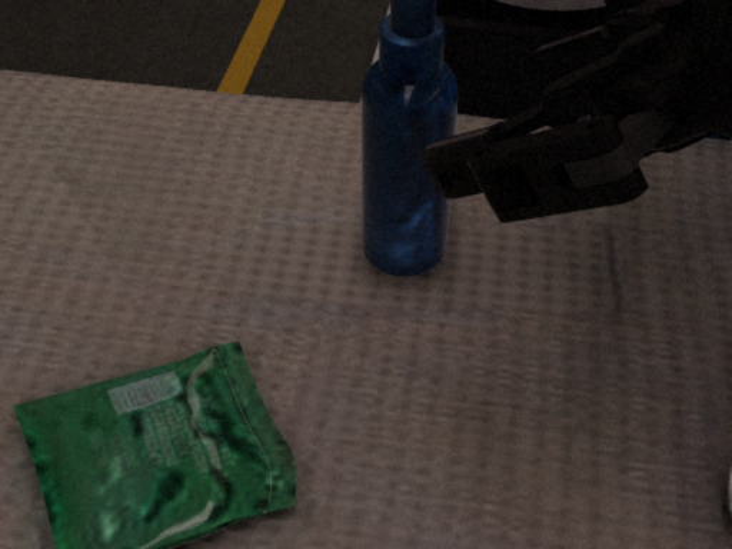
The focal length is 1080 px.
### For my depth test, please say which of the green flat packet near (100,445) and the surface at (612,96) is the farther object.
A: the green flat packet near (100,445)
B: the surface at (612,96)
A

### How far from the surface at (612,96) is the blue spray bottle near (415,83)?
A: 35.5 centimeters
B: 11.1 centimeters
C: 24.1 centimeters
D: 16.3 centimeters
B

### Relative to the camera, is the surface at (708,32) farther off than the blue spray bottle near (415,83)?
A: No
B: Yes
A

